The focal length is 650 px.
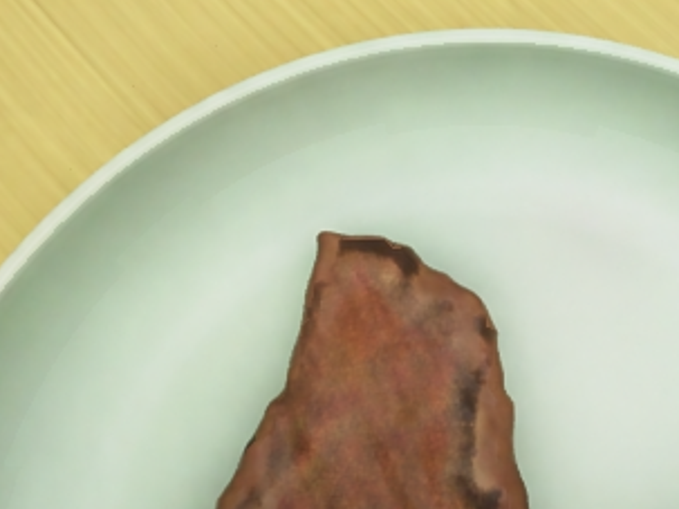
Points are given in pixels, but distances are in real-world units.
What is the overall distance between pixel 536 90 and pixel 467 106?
0.015 meters

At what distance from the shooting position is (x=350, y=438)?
12.7cm

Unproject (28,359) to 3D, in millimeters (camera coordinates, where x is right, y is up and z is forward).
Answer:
(-56, -20, 132)

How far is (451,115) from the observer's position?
0.456 feet

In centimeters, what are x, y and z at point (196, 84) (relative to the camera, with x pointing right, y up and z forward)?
(-3.3, 4.1, 16.8)

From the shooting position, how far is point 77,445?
138 millimetres

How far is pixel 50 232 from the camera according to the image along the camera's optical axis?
124 mm

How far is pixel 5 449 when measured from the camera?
0.431ft

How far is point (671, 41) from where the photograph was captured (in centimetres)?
15.6

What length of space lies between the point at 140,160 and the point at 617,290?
99 mm

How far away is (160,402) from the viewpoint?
142 mm

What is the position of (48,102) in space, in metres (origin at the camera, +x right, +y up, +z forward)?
(-0.067, 0.036, 0.171)

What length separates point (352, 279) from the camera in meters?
0.137

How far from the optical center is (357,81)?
131 millimetres
